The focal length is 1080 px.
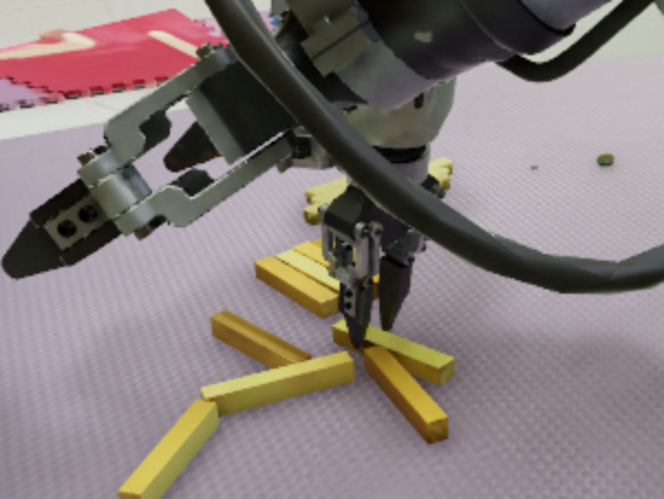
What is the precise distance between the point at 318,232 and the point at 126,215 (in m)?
0.679

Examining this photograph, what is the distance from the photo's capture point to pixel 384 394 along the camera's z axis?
29.25 inches

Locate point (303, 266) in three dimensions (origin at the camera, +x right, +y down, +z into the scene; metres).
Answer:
(-0.023, 0.014, 0.899)

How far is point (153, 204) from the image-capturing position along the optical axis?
12.57 inches

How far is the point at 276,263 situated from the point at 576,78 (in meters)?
0.625

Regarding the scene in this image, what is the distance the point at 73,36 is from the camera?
1.674 meters

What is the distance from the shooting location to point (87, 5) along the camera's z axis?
190.0cm

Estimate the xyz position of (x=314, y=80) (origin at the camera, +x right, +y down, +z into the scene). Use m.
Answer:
(-0.005, -0.050, 0.328)

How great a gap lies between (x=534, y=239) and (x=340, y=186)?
207mm

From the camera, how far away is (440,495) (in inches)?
25.10

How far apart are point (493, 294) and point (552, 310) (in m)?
0.054

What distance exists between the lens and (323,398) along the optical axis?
0.745 metres

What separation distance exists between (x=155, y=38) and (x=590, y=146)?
0.748 m

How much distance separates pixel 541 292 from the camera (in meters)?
0.857

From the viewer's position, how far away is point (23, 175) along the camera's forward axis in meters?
1.176

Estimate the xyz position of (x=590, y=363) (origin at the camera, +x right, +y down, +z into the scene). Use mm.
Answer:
(184, 81, 755)

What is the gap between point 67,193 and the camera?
335mm

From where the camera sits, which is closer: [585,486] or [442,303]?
[585,486]
